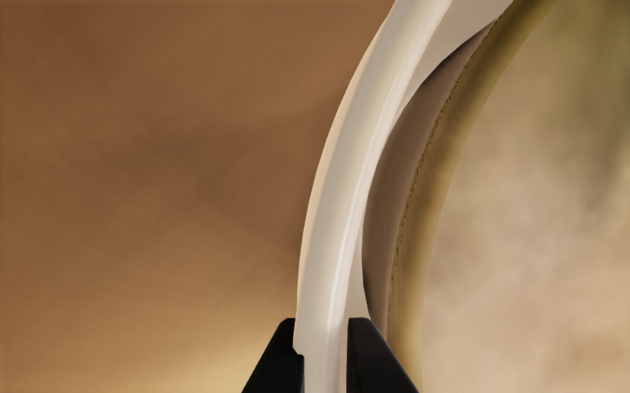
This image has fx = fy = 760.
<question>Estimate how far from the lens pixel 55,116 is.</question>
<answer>16.8 cm</answer>
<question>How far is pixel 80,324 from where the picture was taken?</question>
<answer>18.1 cm</answer>
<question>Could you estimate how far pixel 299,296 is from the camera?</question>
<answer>9.2 cm</answer>
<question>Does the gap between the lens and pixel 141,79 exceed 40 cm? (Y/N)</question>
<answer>N</answer>
